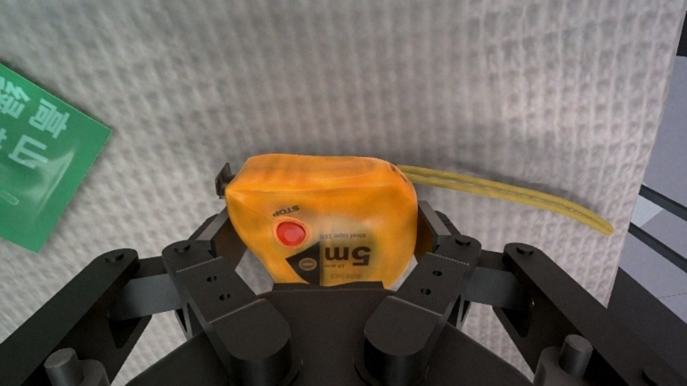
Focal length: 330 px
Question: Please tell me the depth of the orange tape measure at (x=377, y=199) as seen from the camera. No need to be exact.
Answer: 5 in

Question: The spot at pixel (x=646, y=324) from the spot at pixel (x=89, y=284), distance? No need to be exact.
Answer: 24 in

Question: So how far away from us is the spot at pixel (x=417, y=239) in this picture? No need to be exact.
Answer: 6 in

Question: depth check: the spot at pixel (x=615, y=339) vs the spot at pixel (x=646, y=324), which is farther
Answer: the spot at pixel (x=646, y=324)

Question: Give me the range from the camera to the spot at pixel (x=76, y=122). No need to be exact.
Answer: 6 in

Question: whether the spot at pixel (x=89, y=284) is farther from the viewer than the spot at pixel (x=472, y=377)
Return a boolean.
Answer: true

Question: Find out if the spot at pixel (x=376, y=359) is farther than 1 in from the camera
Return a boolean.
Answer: true

